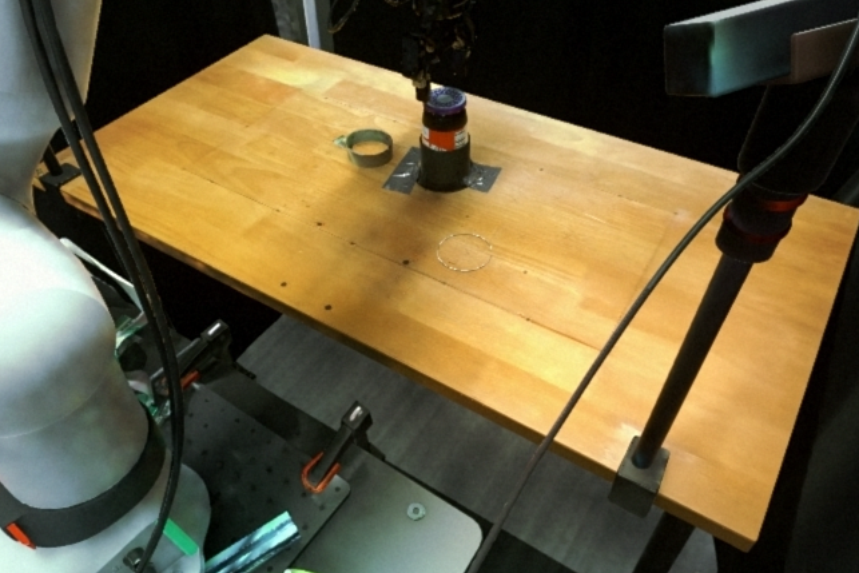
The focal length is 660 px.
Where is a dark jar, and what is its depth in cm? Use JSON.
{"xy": [444, 126], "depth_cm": 97.7}
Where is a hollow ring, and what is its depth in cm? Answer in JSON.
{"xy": [364, 160], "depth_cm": 108.1}
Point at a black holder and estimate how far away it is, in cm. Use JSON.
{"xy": [462, 168], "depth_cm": 103.8}
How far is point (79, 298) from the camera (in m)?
0.345
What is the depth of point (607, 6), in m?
1.302
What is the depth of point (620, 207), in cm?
100.4
